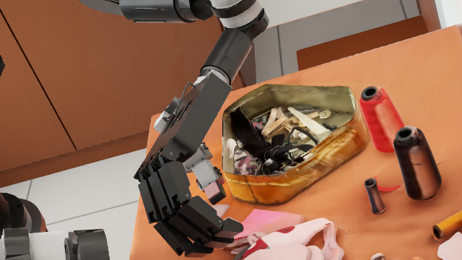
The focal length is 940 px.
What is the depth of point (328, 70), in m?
1.70
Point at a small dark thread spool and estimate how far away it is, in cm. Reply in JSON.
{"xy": [380, 209], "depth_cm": 136.4}
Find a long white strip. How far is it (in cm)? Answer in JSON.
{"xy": [308, 122], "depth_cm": 158.0}
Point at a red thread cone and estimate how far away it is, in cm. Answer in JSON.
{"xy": [385, 119], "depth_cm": 141.9}
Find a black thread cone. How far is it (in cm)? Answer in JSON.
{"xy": [427, 178], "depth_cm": 133.0}
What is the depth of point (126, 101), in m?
2.98
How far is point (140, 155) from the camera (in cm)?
309.3
